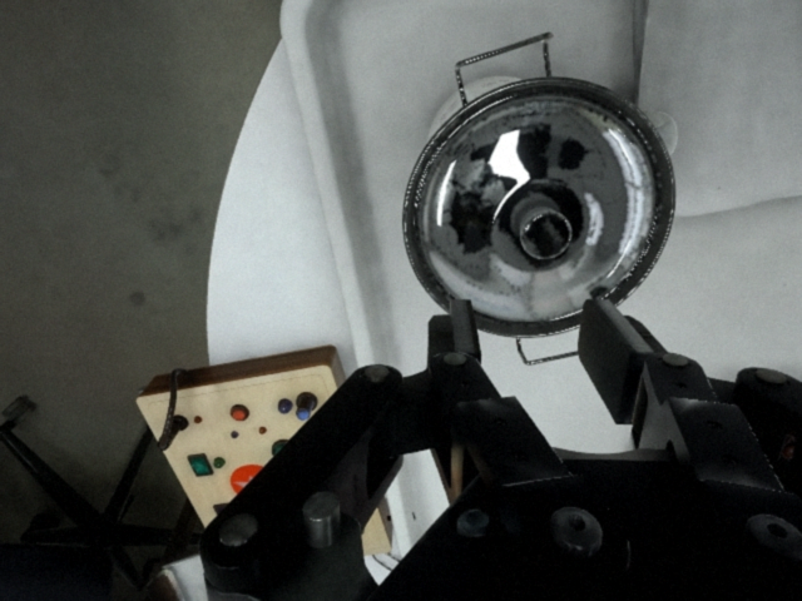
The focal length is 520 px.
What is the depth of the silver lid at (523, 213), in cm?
18.5
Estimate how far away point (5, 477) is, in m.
1.479
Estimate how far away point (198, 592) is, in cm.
100.9
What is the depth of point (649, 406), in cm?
11.4
